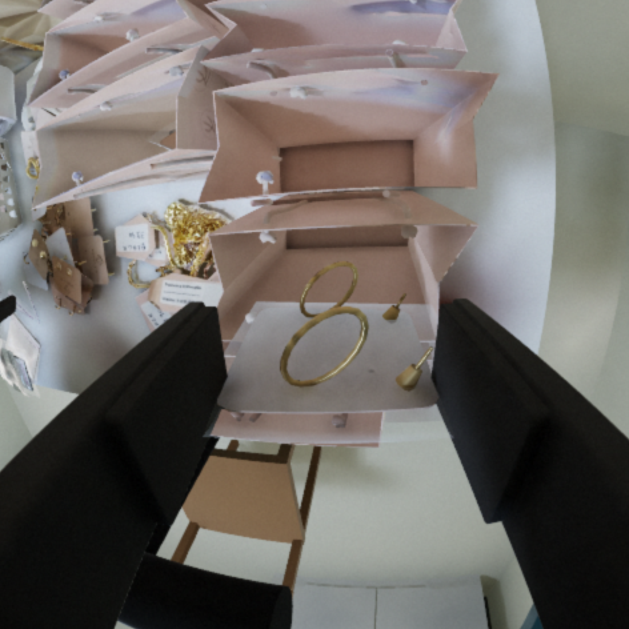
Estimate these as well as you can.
The surface at (x=349, y=17) closer than 20cm to the lens? Return JSON.

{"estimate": true}

the surface at (x=219, y=339) vs the white basket at (x=5, y=223), which is further away
Return JSON.

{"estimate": "white basket at (x=5, y=223)"}

Need depth of the earring card at (x=367, y=393) from the camera. Answer in centimeters. Return JSON.

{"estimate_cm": 7.2}

Q: distance between the white basket at (x=5, y=223) and the surface at (x=541, y=483), in centimeters? Return JSON.

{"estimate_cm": 48.8}

